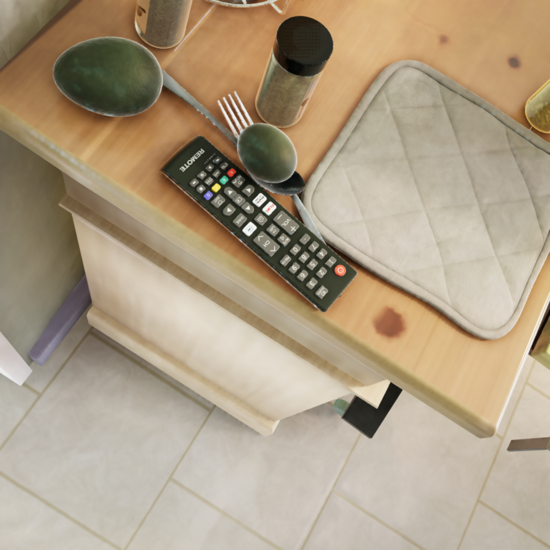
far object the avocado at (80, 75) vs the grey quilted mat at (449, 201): the grey quilted mat
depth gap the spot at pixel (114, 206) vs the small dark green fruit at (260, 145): 0.232 metres
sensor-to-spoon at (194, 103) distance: 0.503 metres
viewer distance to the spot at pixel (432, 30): 0.603 metres
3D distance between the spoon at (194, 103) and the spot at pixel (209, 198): 0.090 metres
